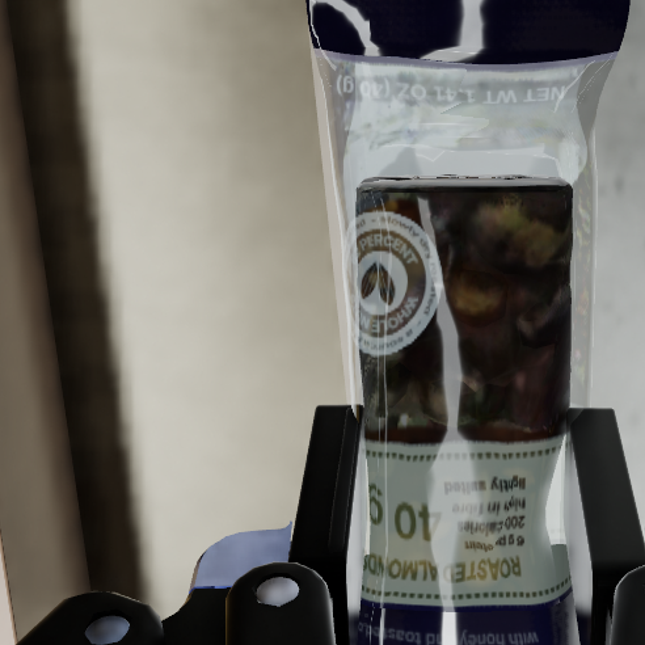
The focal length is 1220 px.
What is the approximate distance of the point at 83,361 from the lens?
402 mm

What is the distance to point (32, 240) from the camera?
1.228 ft

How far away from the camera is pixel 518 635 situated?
7.04 inches

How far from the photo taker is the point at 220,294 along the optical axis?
0.401 meters

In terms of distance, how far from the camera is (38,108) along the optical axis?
382 mm

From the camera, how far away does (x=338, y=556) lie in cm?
15.3

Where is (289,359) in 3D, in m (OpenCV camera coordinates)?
(-0.011, 0.012, 0.408)

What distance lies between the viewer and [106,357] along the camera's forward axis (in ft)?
1.320

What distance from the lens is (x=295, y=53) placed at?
0.385 m

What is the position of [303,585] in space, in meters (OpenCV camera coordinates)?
(-0.002, 0.030, 0.145)

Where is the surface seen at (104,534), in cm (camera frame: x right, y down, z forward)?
(-7.0, 6.8, 41.6)

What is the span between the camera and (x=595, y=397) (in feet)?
0.808
